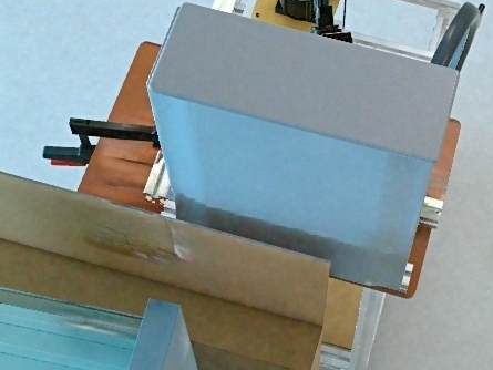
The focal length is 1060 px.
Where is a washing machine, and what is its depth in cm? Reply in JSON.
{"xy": [358, 185], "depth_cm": 144.1}
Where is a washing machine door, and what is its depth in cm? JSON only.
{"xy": [451, 44], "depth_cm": 158.2}
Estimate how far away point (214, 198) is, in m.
1.600
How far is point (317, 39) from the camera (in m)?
1.402
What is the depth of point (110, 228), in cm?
172.8
